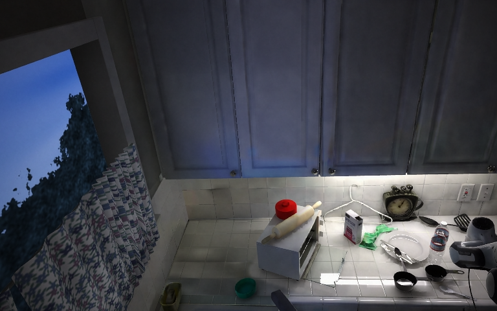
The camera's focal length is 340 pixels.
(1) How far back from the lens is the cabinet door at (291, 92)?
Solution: Looks like 1.4 metres.
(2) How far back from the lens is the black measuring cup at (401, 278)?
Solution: Looks like 1.6 metres.
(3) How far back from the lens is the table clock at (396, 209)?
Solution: Looks like 1.9 metres.
